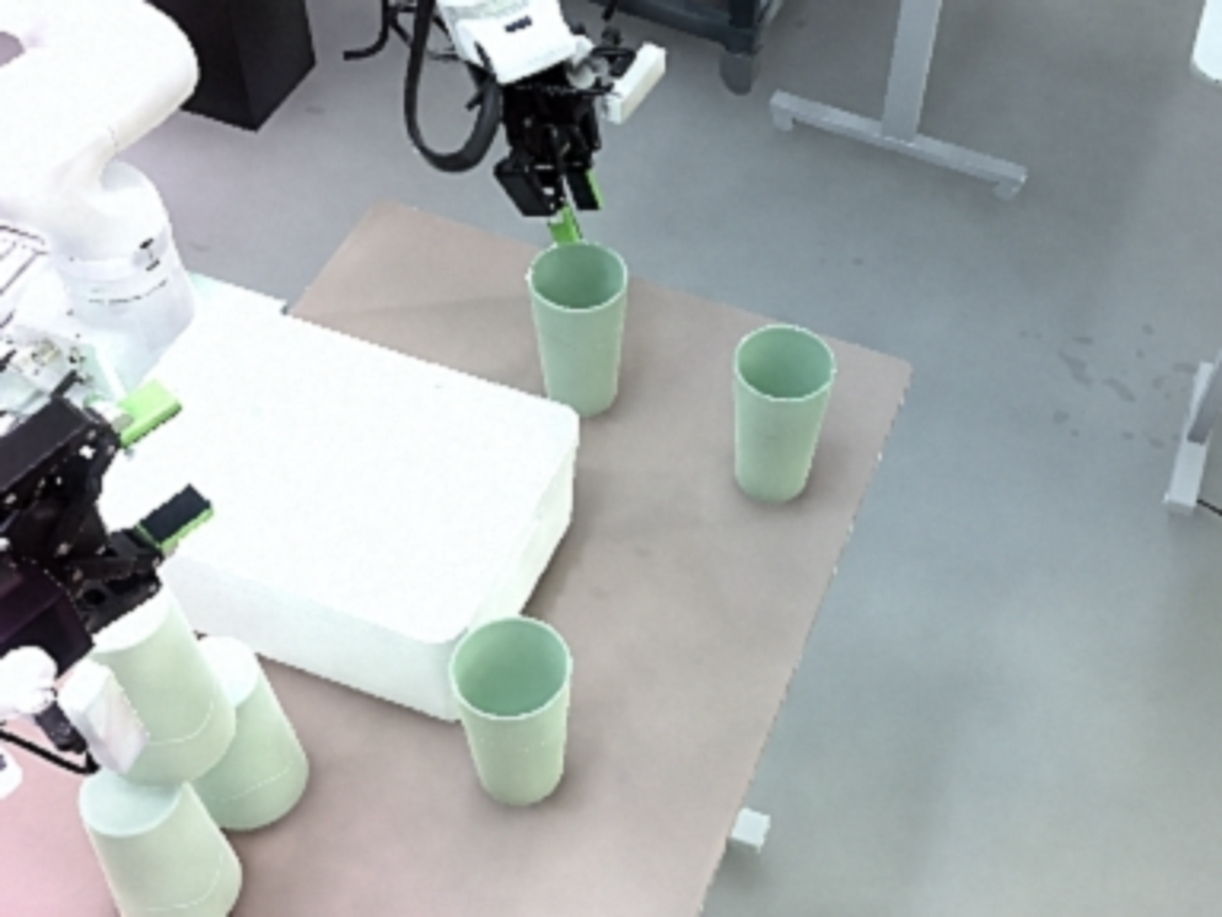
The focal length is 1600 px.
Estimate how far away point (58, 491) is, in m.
0.820
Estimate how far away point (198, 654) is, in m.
1.047
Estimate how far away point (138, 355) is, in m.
1.594
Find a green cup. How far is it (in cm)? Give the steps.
Location: (587, 342)
Endpoints: (538, 329), (622, 329)
Size in the image = 622 - 538 = 84 px
Physical size ≈ 7.5 cm
Depth = focal length × physical size / size in the image = 1600 × 7.5 / 84 = 142.9 cm
